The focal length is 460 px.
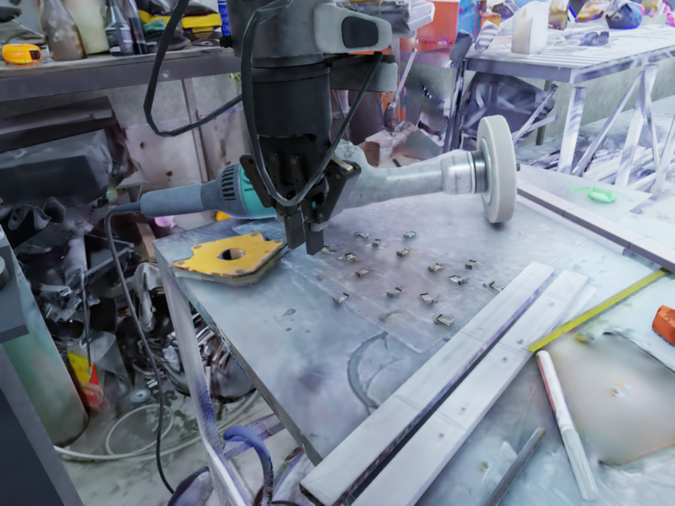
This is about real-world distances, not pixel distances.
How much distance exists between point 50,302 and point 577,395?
51.98 inches

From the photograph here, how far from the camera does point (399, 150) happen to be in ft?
5.602

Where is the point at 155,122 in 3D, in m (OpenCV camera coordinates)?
(-0.836, -0.600, 2.127)

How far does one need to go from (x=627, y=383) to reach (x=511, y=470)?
0.457 ft

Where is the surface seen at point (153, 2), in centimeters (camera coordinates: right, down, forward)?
(-52.6, -71.8, 132.7)

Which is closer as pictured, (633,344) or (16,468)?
(633,344)

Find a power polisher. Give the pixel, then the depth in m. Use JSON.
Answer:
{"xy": [494, 152], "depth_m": 0.542}

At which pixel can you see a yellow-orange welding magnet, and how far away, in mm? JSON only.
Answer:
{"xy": [222, 260], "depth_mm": 541}

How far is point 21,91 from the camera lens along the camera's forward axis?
111.4cm

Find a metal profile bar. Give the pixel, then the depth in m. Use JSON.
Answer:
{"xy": [660, 255], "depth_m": 0.491}

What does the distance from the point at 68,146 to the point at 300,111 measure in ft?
3.641

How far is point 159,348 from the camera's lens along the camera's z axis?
4.946ft

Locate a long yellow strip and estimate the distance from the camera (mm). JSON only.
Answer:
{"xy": [593, 312], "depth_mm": 430}

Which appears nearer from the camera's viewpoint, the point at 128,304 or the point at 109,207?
the point at 128,304

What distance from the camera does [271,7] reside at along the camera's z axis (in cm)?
20.0

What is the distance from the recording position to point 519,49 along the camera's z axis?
2.046 metres

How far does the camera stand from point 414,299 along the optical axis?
47.9 cm

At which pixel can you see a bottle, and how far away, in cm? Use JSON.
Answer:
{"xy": [60, 38], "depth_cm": 115.6}

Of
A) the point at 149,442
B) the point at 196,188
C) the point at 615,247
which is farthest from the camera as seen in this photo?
the point at 149,442

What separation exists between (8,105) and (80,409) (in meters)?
1.219

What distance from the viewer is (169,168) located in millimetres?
2240

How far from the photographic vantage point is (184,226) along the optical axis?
5.801 feet
